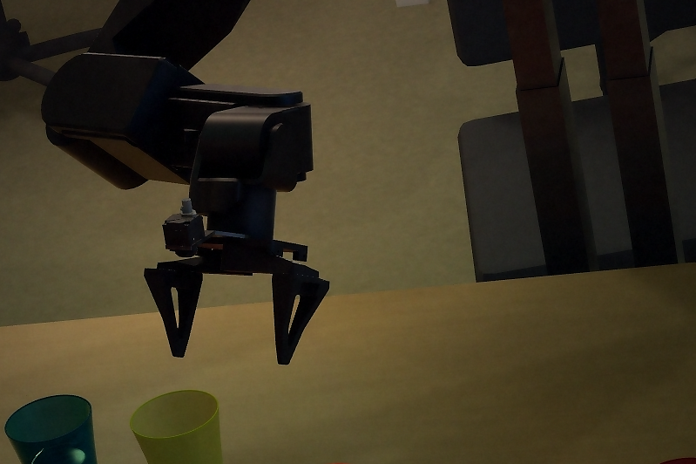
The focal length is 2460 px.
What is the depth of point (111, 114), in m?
2.224
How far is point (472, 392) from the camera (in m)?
2.331
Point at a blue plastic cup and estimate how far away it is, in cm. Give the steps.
Pixel: (47, 458)
Edges: (17, 455), (94, 446)
Size in the image = sqrt((94 - 17)**2 + (455 - 446)**2) = 78 px
True size ~ 6.7 cm
Depth = focal length * true size / size in the image = 2460 * 6.7 / 78 = 211.3 cm
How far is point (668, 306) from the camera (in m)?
2.397
